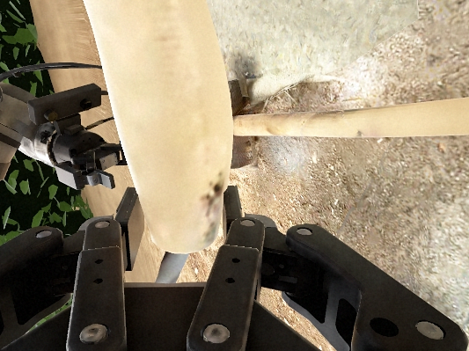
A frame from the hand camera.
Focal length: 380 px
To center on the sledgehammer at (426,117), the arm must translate right.
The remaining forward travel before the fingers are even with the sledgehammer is 249 mm.
